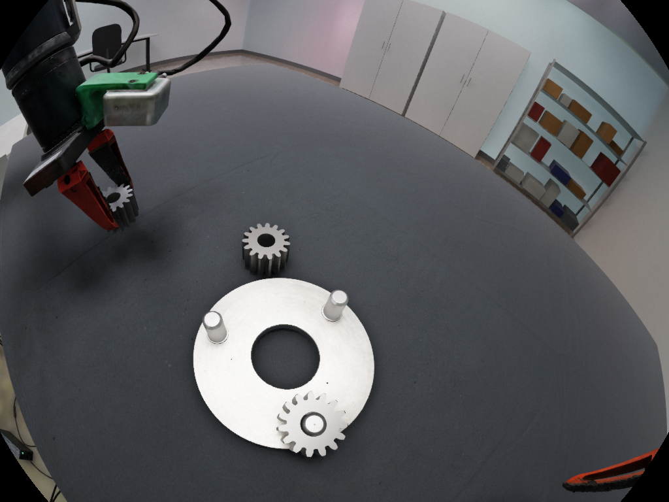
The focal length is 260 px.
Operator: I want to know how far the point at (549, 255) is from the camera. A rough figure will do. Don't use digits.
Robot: sixteen inches
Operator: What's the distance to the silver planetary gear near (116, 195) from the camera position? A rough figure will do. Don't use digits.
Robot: seven inches
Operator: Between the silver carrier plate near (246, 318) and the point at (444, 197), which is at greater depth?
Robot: the point at (444, 197)
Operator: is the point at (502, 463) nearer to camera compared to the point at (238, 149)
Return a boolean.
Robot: true
